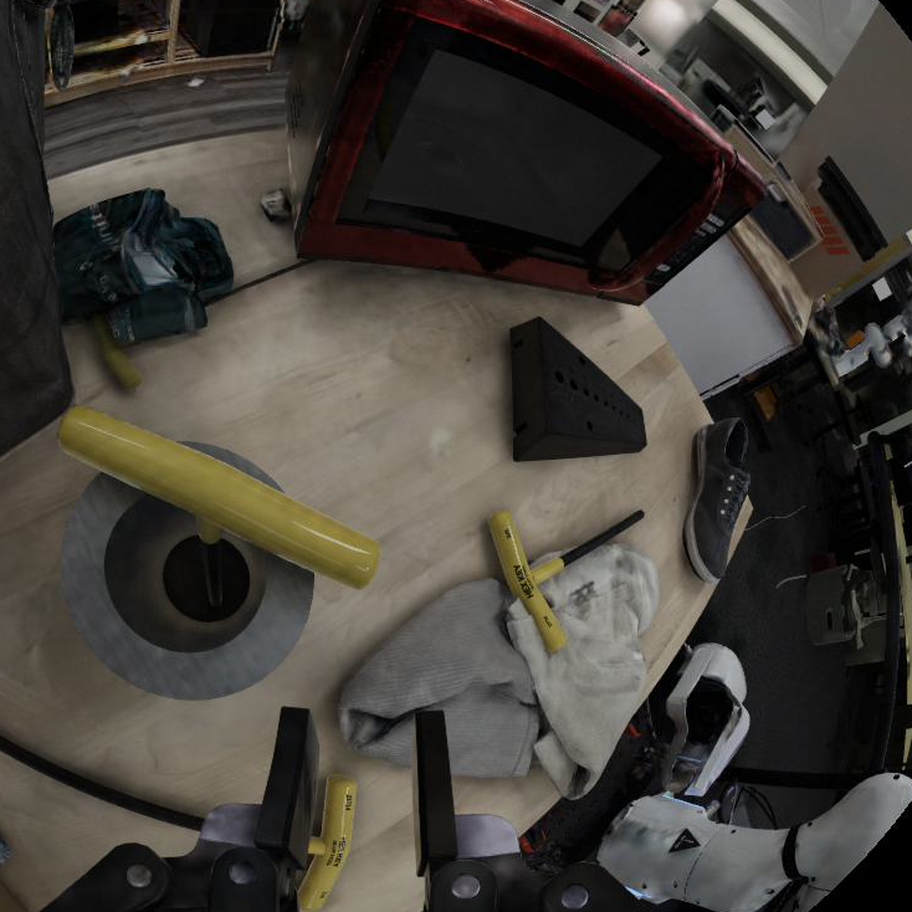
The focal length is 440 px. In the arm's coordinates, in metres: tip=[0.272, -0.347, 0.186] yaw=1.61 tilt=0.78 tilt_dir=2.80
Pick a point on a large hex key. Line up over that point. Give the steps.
Large hex key: pixel (218, 498)
Spot straight below the gripper: (275, 640)
Gap right in the image ≈ -0.040 m
Gap up in the image ≈ 0.064 m
Image right, in the arm's axes = (cos(yaw), sin(yaw)) = (cos(1.61), sin(1.61)) = (-0.039, 0.999)
Image up, in the arm's axes = (-sin(yaw), cos(yaw)) = (-0.999, -0.039)
Move = gap right * image right + gap up * image up = -0.040 * (-0.039, 0.999) + 0.064 * (-0.999, -0.039) = (-0.062, -0.042) m
New position = tip + move = (0.272, -0.347) + (-0.062, -0.042) = (0.210, -0.389) m
Distance to move = sqrt((-0.062)^2 + (-0.042)^2) = 0.075 m
Lined up already (within 0.02 m)? 0.075 >= 0.02, so no
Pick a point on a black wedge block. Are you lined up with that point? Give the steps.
Black wedge block: pixel (601, 424)
Spot straight below the gripper: (275, 640)
Gap right in the image ≈ 0.305 m
Gap up in the image ≈ 0.196 m
Image right, in the arm's axes = (cos(yaw), sin(yaw)) = (cos(1.61), sin(1.61)) = (-0.039, 0.999)
Image up, in the arm's axes = (-sin(yaw), cos(yaw)) = (-0.999, -0.039)
Move = gap right * image right + gap up * image up = 0.305 * (-0.039, 0.999) + 0.196 * (-0.999, -0.039) = (-0.208, 0.297) m
New position = tip + move = (0.272, -0.347) + (-0.208, 0.297) = (0.064, -0.050) m
Distance to move = sqrt((-0.208)^2 + 0.297^2) = 0.363 m
Lined up (within 0.02 m)? 0.363 >= 0.02, so no
